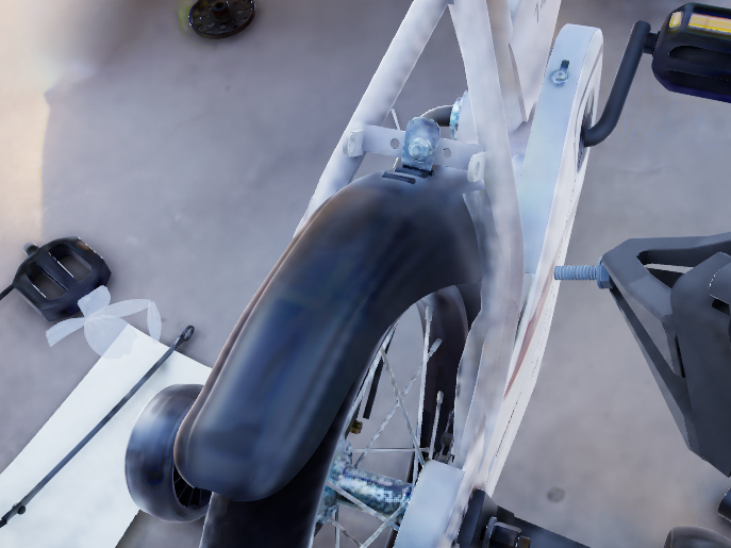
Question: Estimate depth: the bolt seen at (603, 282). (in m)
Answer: The bolt seen at (603, 282) sits about 0.328 m away.

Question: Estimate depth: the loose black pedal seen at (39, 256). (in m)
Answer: The loose black pedal seen at (39, 256) sits about 0.864 m away.

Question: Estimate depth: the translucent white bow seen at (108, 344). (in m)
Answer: The translucent white bow seen at (108, 344) sits about 0.807 m away.

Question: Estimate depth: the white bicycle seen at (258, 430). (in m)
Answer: The white bicycle seen at (258, 430) sits about 0.343 m away.

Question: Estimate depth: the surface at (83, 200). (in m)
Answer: The surface at (83, 200) sits about 0.924 m away.

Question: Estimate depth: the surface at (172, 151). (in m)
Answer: The surface at (172, 151) sits about 0.941 m away.

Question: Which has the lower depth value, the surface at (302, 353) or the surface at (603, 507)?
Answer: The nearer one is the surface at (302, 353).

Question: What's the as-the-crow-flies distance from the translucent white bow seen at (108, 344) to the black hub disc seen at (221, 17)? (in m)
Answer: My estimate is 0.417 m.

